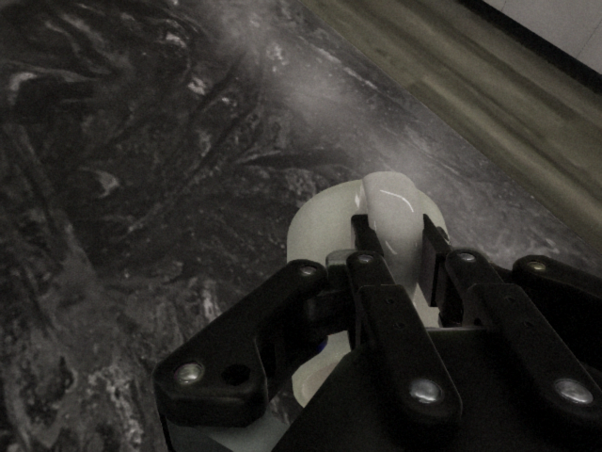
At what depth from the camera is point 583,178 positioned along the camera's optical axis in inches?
59.96

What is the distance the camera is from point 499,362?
85 mm

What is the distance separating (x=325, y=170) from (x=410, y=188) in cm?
25.0

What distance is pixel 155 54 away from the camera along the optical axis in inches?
19.33

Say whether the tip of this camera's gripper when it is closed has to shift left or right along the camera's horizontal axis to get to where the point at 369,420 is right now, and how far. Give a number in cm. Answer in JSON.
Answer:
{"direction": "left", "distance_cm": 2.4}

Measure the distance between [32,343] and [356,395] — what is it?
0.348 meters

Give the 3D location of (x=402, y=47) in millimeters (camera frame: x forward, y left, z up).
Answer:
(1898, -476, 839)

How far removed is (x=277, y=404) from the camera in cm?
30.2

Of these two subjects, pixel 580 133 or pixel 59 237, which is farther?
pixel 580 133

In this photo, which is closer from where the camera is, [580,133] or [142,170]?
[142,170]

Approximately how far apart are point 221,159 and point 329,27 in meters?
0.232

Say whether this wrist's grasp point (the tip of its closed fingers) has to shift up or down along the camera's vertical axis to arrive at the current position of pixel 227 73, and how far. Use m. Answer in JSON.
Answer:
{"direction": "up", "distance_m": 0.181}

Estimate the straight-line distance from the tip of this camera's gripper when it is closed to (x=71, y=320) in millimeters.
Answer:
295

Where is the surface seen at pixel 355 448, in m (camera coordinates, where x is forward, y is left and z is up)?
(0.068, -0.009, -0.038)

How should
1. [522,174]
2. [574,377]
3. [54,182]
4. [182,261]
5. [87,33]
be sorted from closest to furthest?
[574,377] < [182,261] < [54,182] < [87,33] < [522,174]

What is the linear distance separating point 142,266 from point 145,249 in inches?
0.69

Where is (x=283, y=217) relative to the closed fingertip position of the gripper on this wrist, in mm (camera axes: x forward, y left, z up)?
(208, 53, 11)

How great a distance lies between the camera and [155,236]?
1.223 feet

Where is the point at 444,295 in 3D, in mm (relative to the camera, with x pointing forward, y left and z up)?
(128, -46, -22)

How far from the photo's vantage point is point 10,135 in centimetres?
43.8

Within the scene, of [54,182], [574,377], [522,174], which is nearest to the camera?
[574,377]

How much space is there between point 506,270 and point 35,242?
1.307 ft

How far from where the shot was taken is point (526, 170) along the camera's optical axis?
1548 mm

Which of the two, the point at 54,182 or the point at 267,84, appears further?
the point at 267,84

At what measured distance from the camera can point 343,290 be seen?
118 millimetres

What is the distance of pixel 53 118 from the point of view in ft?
1.468

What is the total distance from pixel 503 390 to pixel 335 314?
0.052m
